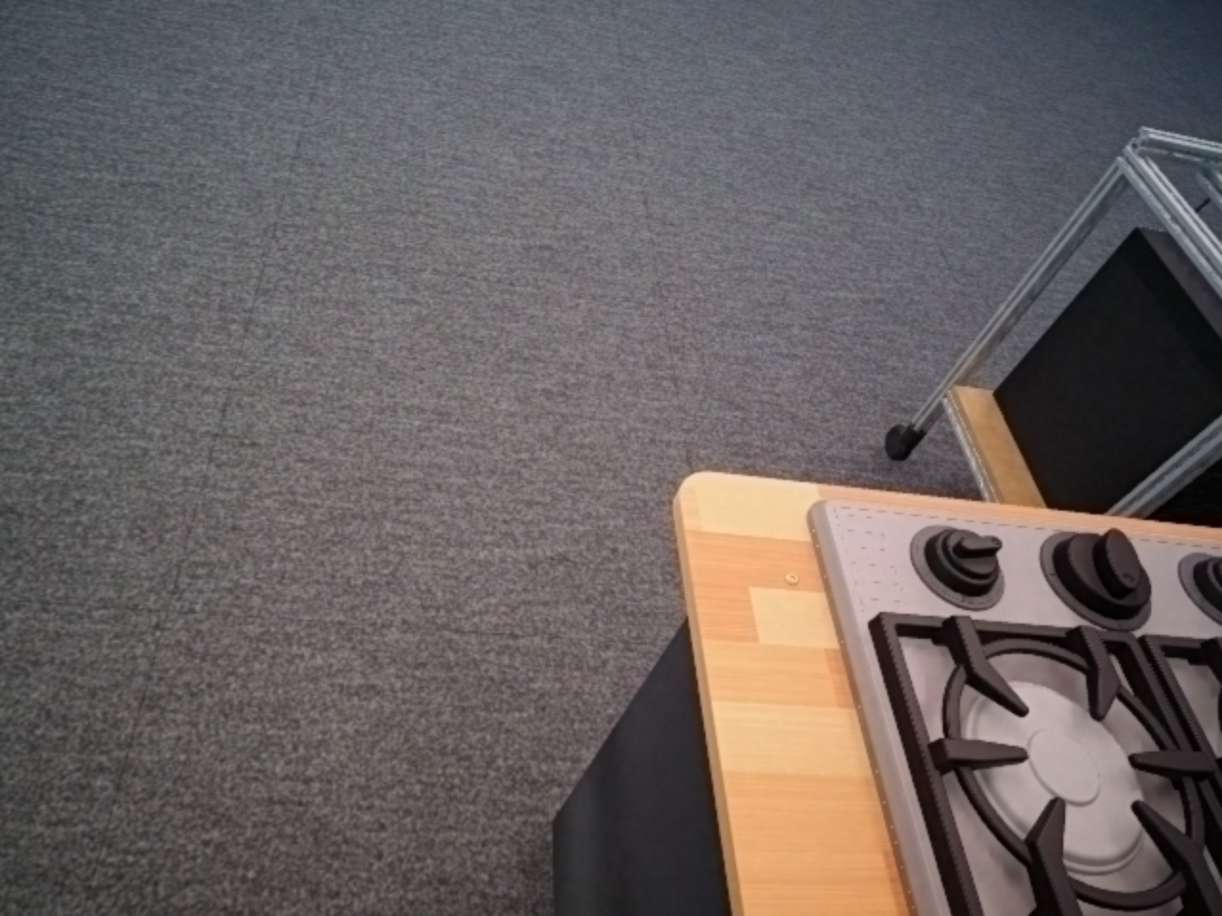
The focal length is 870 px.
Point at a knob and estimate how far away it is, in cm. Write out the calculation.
Location: (1113, 588)
Endpoints: (1081, 533), (1124, 619)
Size in pixels = sqrt((1124 - 1081)^2 + (619 - 533)^2) = 96 px
Physical size: about 4.6 cm
Depth = focal length * physical size / size in pixels = 870 * 4.6 / 96 = 41.7 cm
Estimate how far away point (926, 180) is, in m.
1.850
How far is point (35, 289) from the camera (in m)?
1.110
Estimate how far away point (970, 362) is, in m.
1.104
